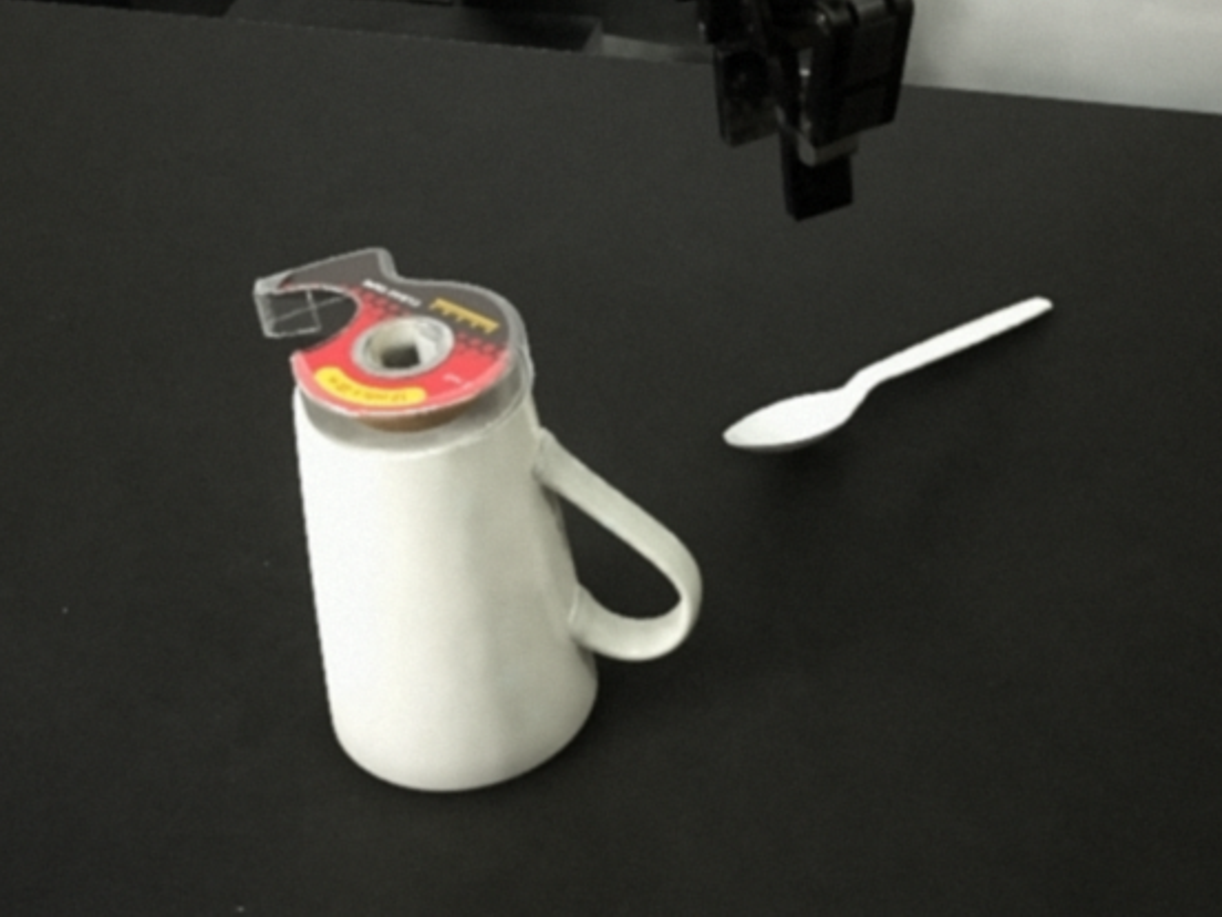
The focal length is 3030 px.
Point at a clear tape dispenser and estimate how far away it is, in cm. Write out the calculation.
Location: (417, 388)
Opposite edges: (296, 381), (519, 317)
Size in the image = sqrt((519 - 296)**2 + (381 - 317)**2) = 232 px
Actual size ~ 6.8 cm
Distance from the camera = focal length * actual size / size in the image = 3030 * 6.8 / 232 = 88.8 cm
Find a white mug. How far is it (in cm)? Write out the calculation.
Location: (479, 579)
Opposite edges: (314, 596), (690, 554)
Size in the image = sqrt((690 - 314)**2 + (596 - 554)**2) = 378 px
Actual size ~ 11.4 cm
Distance from the camera = focal length * actual size / size in the image = 3030 * 11.4 / 378 = 91.4 cm
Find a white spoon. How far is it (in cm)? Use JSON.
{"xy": [809, 421], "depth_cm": 106.9}
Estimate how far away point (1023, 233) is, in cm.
115.5
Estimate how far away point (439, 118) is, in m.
1.254
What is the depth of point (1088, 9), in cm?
168.1
